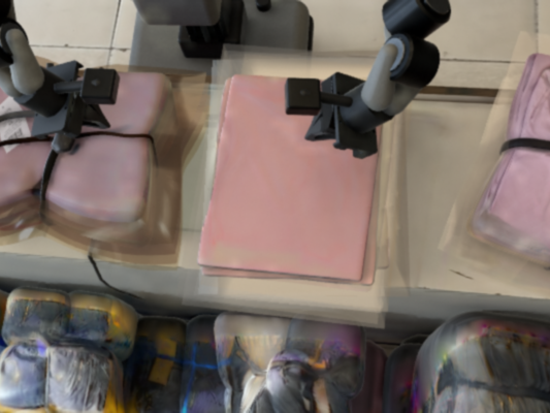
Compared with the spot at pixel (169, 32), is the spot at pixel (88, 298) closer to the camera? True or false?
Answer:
true
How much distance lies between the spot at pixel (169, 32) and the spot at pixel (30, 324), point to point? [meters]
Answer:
around 0.90 meters
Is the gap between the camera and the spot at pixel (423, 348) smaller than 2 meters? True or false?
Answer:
true
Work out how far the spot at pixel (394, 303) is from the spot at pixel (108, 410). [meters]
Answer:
around 0.56 meters
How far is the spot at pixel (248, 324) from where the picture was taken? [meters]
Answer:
around 1.41 meters
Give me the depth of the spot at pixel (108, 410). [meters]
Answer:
around 1.33 meters
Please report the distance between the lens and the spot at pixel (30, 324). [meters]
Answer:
around 1.37 meters
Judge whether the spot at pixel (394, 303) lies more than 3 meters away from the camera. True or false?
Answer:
false
